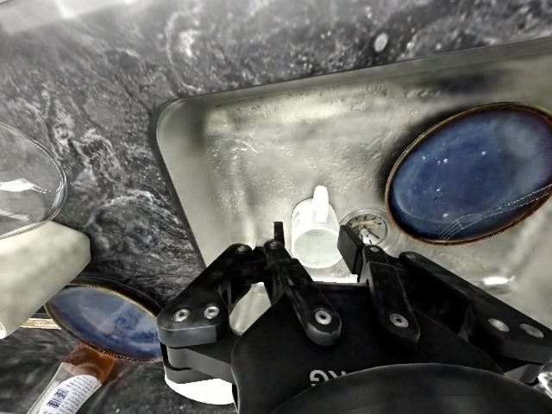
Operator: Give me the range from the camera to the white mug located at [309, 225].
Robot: 29.2 centimeters.
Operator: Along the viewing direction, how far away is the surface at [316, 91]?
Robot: 26.6 centimeters.
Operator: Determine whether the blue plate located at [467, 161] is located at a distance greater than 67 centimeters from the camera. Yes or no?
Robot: No.
